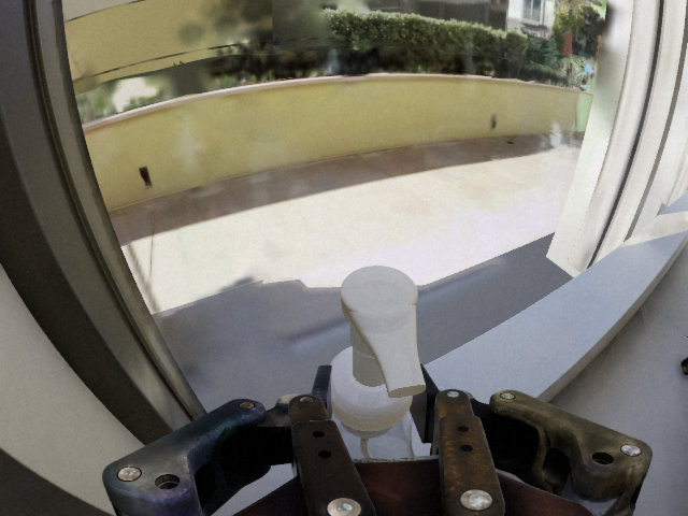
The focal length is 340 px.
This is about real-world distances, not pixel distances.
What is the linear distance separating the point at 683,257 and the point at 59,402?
1.260 metres

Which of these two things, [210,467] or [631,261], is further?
[631,261]

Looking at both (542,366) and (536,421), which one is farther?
(542,366)

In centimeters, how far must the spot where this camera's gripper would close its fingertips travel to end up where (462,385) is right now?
20.6

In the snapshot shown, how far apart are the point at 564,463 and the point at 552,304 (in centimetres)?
38.1

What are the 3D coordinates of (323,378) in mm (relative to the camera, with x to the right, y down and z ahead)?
(-8, 48, 130)

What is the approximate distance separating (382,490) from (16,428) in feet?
0.494

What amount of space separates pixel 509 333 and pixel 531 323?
0.041m

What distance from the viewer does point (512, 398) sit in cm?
9.8

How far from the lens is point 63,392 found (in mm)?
139

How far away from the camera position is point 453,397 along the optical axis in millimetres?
104

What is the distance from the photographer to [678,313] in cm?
49.2

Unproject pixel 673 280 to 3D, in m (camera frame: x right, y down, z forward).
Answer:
(0.826, 0.055, 0.579)

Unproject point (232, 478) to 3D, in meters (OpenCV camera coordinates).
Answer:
(-0.035, 0.070, 0.089)

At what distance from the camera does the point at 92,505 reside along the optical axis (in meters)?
0.113

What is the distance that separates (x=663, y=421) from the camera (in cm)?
32.0

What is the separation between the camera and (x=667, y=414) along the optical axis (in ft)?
1.076

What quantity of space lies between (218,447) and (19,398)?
113mm

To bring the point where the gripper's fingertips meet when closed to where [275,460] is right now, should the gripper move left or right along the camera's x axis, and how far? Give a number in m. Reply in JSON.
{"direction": "left", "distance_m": 0.034}

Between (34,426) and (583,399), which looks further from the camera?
(583,399)

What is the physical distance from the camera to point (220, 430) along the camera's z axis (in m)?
0.083

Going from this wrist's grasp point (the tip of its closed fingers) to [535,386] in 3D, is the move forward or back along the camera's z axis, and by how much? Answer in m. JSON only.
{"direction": "forward", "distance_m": 0.153}

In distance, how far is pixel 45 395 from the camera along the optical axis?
11.9 centimetres

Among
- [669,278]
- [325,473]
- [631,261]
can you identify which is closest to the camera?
[325,473]

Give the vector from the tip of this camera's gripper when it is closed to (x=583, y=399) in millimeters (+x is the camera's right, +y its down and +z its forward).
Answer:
(333, 146, 231)

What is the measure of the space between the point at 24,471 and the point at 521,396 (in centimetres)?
20.2

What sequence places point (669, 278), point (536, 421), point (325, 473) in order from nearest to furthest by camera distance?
point (325, 473) < point (536, 421) < point (669, 278)
